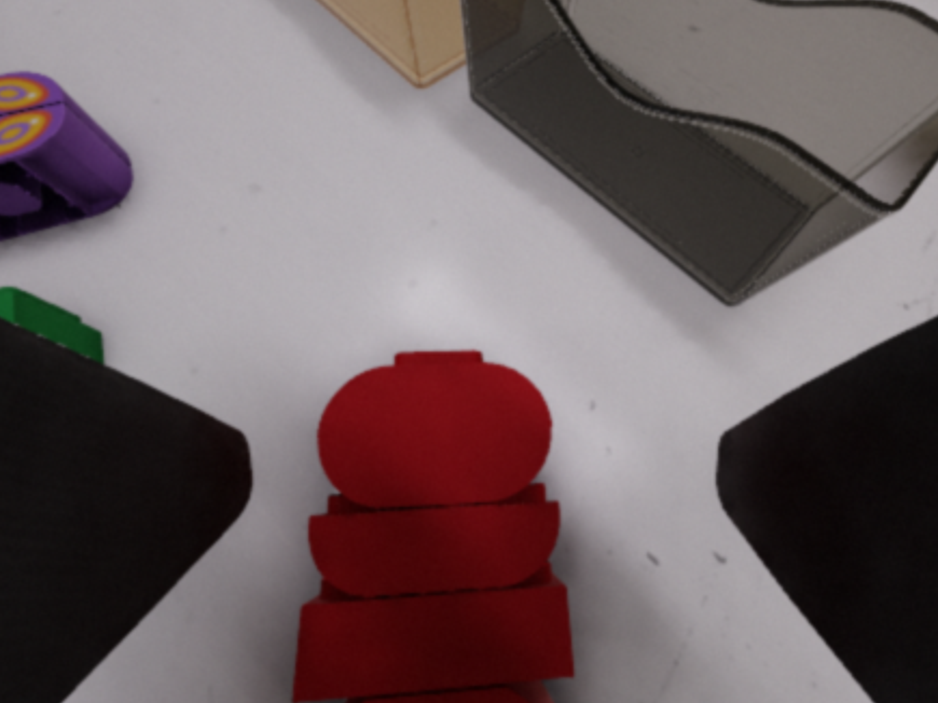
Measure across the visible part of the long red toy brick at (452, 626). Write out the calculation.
Actual span ≈ 6.4 cm
Edges: (297, 642), (569, 615)
Span in the image = √((569 − 297)² + (642 − 615)²) = 273 px
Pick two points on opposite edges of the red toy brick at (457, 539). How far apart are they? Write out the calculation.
Actual span ≈ 6.2 cm
Edges: (310, 547), (558, 534)
Span in the image = √((558 − 310)² + (547 − 534)²) = 248 px
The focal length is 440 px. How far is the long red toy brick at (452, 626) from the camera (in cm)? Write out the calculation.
Distance = focal length × actual span ÷ span in the image = 440 × 6.4 ÷ 273 = 10.3 cm
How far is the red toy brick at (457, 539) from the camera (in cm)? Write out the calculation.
Distance = focal length × actual span ÷ span in the image = 440 × 6.2 ÷ 248 = 11.0 cm
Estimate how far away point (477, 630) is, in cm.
10.3
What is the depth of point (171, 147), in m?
0.183
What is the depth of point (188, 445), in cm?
6.3
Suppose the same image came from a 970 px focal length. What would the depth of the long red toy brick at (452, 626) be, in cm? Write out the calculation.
Distance = focal length × actual span ÷ span in the image = 970 × 6.4 ÷ 273 = 22.7 cm
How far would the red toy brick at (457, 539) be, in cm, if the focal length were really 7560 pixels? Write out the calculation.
Distance = focal length × actual span ÷ span in the image = 7560 × 6.2 ÷ 248 = 189.0 cm
